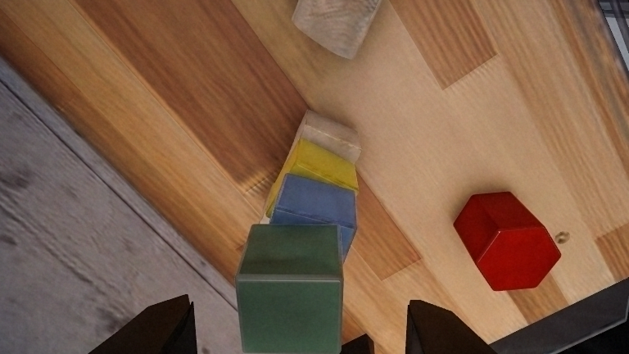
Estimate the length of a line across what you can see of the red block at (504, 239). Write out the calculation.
Real span ≈ 3.7 cm
Edges: (473, 261), (537, 218)
Span in pixels = sqrt((537 - 473)^2 + (261 - 218)^2) = 77 px
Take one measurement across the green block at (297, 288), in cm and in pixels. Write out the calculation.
Real span ≈ 2.9 cm
Edges: (235, 288), (343, 288)
Span in pixels = 343 - 235 = 108 px
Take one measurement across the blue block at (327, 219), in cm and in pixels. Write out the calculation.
Real span ≈ 2.9 cm
Edges: (275, 201), (357, 229)
Span in pixels = sqrt((357 - 275)^2 + (229 - 201)^2) = 87 px
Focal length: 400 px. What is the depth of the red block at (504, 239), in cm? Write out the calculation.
Depth = focal length * real span / span in pixels = 400 * 3.7 / 77 = 19.2 cm
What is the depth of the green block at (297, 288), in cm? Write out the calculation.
Depth = focal length * real span / span in pixels = 400 * 2.9 / 108 = 10.7 cm
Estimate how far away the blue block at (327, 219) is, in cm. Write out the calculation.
Depth = focal length * real span / span in pixels = 400 * 2.9 / 87 = 13.3 cm
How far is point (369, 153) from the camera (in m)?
0.217
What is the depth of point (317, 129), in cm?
18.1
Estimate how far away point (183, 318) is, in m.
0.092
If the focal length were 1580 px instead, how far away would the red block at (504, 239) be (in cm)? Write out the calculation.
Depth = focal length * real span / span in pixels = 1580 * 3.7 / 77 = 75.9 cm
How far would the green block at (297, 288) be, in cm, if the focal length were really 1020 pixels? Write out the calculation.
Depth = focal length * real span / span in pixels = 1020 * 2.9 / 108 = 27.4 cm
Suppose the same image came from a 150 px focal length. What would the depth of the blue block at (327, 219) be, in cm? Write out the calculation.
Depth = focal length * real span / span in pixels = 150 * 2.9 / 87 = 5.0 cm
